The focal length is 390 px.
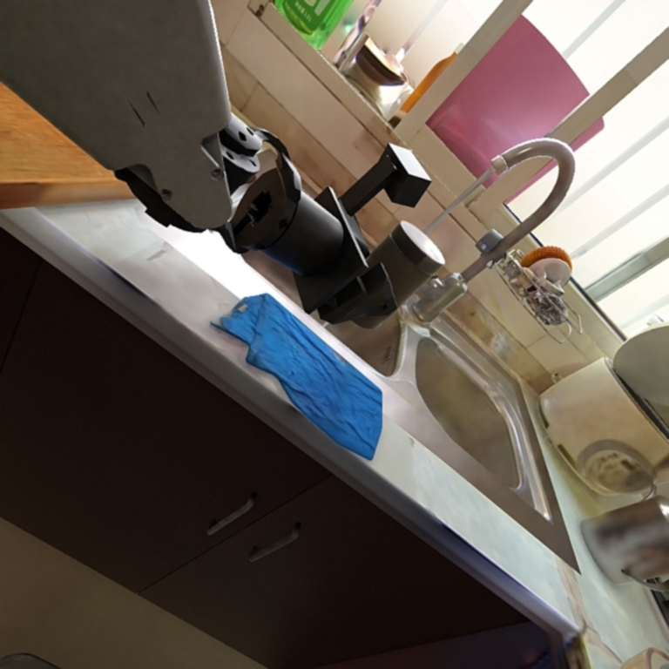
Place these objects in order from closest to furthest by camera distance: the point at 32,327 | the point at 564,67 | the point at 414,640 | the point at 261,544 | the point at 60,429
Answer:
the point at 32,327, the point at 60,429, the point at 261,544, the point at 414,640, the point at 564,67

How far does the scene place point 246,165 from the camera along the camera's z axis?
23.5 centimetres

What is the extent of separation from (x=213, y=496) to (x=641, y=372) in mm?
903

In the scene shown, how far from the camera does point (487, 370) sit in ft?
2.77

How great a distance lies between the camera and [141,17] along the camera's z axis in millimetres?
144

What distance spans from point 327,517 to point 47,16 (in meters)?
0.52

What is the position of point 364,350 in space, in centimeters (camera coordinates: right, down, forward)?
(6.2, 3.3, 79.5)

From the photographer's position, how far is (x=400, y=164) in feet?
0.93

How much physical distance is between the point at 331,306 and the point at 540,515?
52.1cm

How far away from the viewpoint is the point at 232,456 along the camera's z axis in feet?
1.55

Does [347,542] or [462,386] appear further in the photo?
[462,386]

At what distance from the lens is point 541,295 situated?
2.164 feet

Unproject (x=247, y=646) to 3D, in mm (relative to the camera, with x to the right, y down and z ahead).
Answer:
(-179, 645, 798)

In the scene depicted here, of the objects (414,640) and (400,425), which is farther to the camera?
(414,640)

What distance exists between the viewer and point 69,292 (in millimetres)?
387

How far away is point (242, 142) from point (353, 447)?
0.981ft

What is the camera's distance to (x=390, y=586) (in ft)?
1.84
